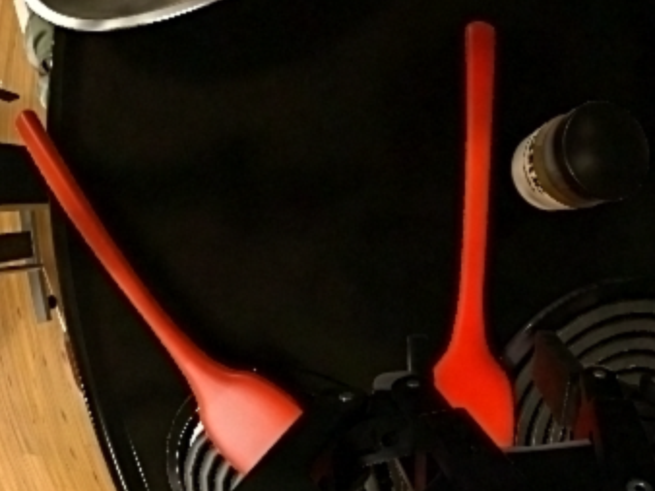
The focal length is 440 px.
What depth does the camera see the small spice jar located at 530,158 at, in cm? It's about 18.2 centimetres away.
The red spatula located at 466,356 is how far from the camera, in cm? Around 22.3 centimetres.
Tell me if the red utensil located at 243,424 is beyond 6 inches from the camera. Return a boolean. true
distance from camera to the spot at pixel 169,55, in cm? Roughly 26.0 centimetres.
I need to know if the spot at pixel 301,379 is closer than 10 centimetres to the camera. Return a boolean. false
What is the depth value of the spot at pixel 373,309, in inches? Somewhere near 9.6 inches.
